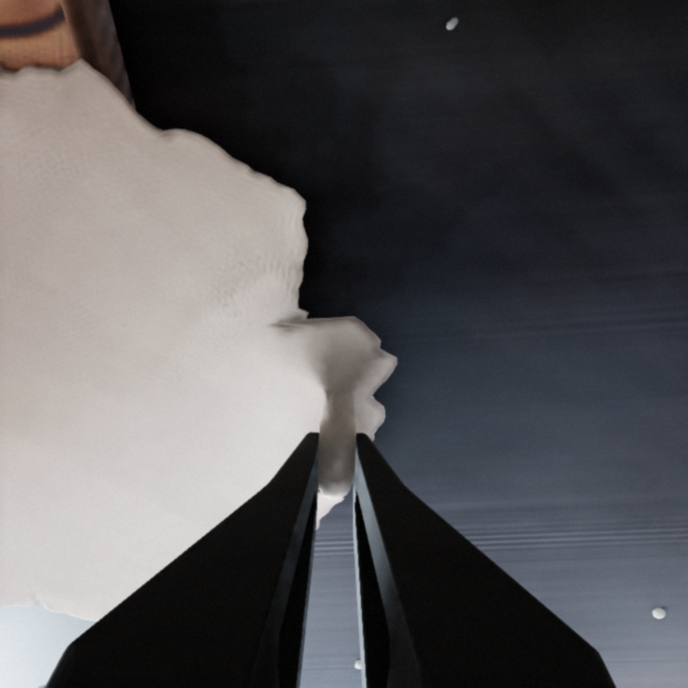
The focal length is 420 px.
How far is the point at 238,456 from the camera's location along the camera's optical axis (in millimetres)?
138

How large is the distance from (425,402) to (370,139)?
0.09m

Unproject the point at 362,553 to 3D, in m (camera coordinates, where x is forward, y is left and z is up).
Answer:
(0.095, -0.004, -0.048)

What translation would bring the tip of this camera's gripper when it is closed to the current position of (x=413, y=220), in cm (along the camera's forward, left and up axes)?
(1.1, -2.3, 6.7)

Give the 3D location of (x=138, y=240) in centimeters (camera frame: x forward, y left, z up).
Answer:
(10.8, 5.4, 2.7)

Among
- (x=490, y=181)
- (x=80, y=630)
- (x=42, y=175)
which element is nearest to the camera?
(x=42, y=175)

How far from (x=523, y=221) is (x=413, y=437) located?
0.288ft

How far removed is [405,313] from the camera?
14.1 centimetres

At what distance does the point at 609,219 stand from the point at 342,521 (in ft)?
0.51

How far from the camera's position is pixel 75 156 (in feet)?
0.33

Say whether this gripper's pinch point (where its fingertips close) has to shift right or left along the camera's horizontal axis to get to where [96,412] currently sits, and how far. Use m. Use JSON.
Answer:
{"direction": "left", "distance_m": 0.076}

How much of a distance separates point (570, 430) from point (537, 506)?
41 millimetres

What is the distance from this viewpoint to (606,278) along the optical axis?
134mm

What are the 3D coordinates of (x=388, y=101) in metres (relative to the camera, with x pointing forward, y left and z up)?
(0.113, -0.012, 0.066)

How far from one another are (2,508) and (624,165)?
0.772 feet

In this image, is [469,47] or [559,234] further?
[559,234]

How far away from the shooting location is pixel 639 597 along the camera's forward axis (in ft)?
0.68

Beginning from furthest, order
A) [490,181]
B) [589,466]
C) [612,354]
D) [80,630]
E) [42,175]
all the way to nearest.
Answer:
1. [80,630]
2. [589,466]
3. [612,354]
4. [490,181]
5. [42,175]

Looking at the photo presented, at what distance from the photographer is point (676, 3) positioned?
10.3 centimetres

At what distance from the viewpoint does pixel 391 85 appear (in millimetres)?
112

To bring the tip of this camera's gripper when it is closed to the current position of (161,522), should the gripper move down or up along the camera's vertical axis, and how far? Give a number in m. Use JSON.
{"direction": "down", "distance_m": 0.036}

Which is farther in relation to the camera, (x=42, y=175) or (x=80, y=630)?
(x=80, y=630)

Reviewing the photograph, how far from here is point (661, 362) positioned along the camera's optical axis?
0.15 metres

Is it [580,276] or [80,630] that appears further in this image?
[80,630]

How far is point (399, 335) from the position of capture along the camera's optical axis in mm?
145

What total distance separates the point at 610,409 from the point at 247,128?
0.16 m

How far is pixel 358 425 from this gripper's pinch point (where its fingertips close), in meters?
0.01
